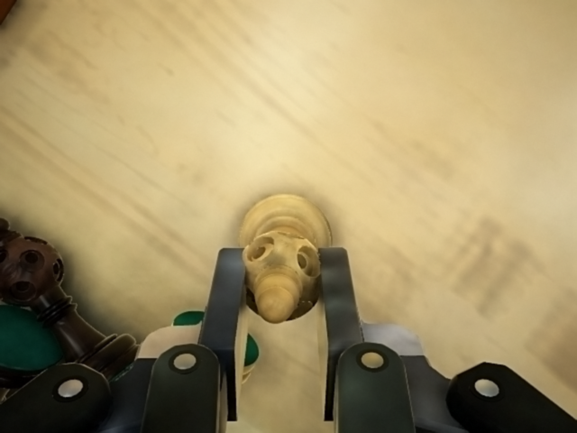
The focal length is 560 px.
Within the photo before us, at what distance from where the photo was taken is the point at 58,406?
0.294 feet

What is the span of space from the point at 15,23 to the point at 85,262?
0.08 meters

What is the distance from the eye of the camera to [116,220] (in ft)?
0.59

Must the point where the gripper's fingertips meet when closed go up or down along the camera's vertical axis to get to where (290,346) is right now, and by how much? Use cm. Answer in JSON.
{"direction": "down", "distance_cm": 2.7}

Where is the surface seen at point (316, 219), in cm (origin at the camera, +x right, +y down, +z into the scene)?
(0.9, 0.1, 16.9)

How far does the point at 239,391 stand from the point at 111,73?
0.353ft

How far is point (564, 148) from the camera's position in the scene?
0.18 metres

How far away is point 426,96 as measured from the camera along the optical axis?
174mm

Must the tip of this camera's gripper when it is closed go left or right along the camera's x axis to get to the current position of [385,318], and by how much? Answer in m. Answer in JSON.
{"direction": "right", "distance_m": 0.034}

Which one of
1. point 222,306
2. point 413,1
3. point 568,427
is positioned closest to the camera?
point 568,427

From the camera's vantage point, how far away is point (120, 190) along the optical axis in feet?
0.59

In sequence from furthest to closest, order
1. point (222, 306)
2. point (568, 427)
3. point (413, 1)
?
1. point (413, 1)
2. point (222, 306)
3. point (568, 427)

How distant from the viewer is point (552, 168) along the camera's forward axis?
0.582ft

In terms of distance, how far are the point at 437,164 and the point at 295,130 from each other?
4.6cm

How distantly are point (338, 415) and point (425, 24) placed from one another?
0.13m

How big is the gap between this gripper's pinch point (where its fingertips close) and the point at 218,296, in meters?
0.03

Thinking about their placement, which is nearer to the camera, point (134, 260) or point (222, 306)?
point (222, 306)

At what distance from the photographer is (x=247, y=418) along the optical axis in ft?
0.63

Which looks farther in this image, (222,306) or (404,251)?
(404,251)

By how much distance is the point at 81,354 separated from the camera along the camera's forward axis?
0.17 m

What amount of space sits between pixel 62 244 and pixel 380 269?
104mm

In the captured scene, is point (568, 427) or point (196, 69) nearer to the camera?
point (568, 427)

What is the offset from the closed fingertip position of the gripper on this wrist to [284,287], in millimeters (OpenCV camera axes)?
(1, -2, -26)

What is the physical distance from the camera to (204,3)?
17.1 cm

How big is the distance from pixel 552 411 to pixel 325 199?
0.10 meters

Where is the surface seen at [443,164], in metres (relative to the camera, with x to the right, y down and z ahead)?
(0.049, -0.016, 0.178)

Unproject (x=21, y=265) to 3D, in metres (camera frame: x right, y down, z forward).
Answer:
(-0.078, 0.014, 0.163)
